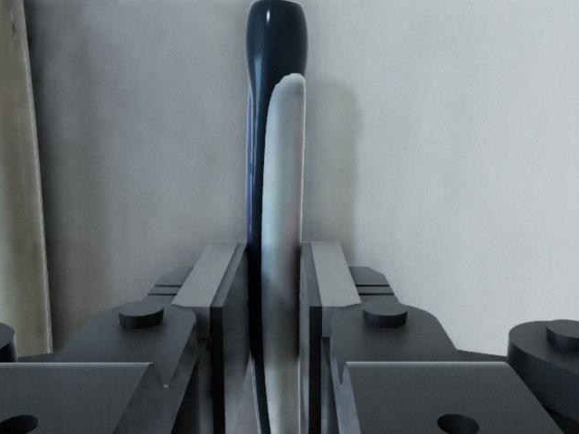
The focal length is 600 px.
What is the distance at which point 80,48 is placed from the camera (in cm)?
12.1

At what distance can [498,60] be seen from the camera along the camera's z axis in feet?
0.396

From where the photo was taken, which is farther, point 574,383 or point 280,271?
point 280,271

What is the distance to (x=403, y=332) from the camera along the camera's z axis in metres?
0.064

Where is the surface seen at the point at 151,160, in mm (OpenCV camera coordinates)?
(-29, -12, 125)

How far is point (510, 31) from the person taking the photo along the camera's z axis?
12.0 cm

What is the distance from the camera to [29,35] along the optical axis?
0.397 feet

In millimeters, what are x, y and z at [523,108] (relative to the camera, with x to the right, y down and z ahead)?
(47, -22, 122)

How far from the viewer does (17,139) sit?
0.116 meters

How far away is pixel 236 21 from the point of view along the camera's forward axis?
12.0 cm

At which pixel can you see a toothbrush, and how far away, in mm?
(22, 231), 119 mm

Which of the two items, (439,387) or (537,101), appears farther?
(537,101)

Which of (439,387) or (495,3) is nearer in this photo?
(439,387)

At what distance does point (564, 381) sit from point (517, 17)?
8.6cm

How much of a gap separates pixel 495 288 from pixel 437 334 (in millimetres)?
73

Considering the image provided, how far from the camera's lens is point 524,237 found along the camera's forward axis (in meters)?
0.127

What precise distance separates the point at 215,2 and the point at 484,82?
0.184 feet

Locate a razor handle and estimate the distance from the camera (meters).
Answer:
(282,113), 0.098 meters

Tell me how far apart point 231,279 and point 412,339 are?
1.24 inches
